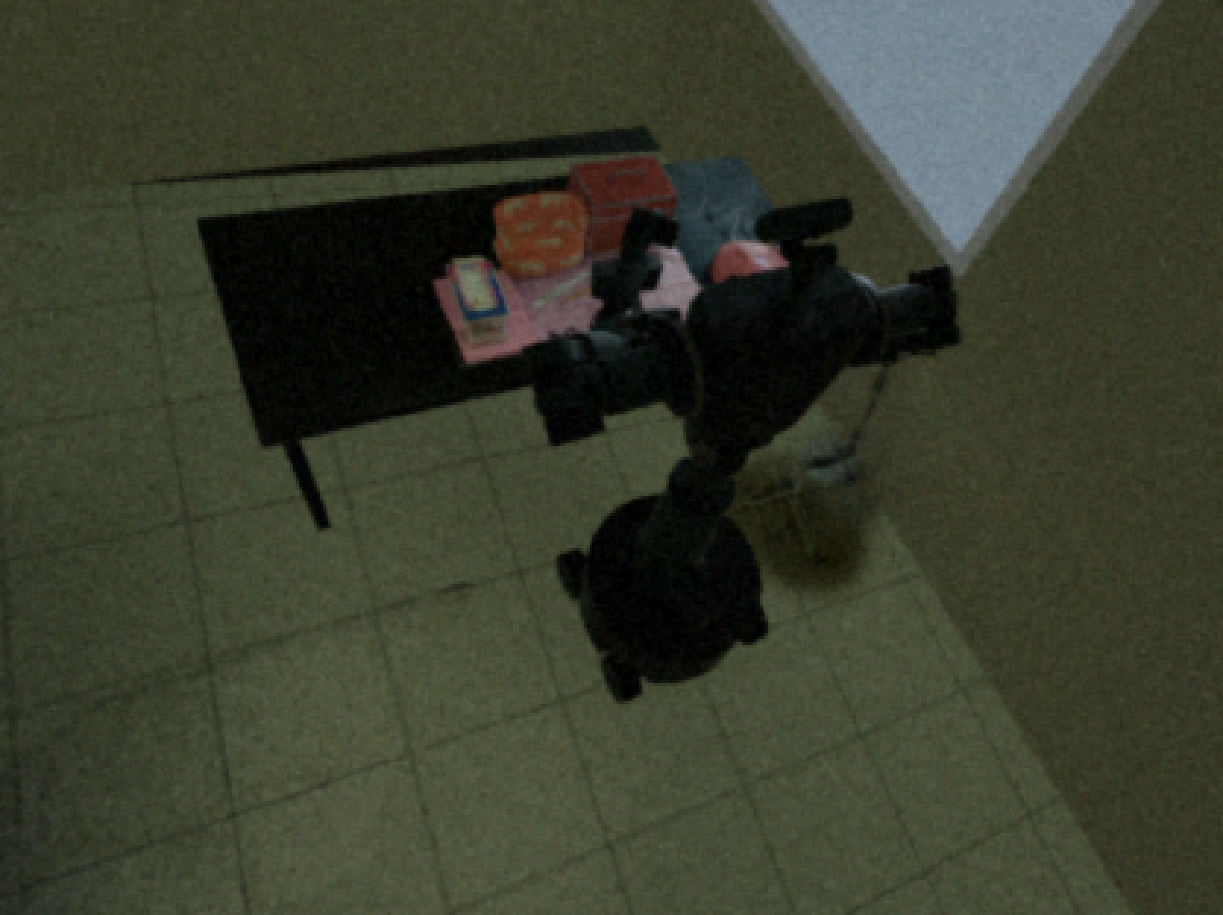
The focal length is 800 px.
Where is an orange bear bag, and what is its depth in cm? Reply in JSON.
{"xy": [538, 224], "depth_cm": 195.7}
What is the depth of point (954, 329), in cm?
153.9
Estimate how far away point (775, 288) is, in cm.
132.3
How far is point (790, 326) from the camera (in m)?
1.281
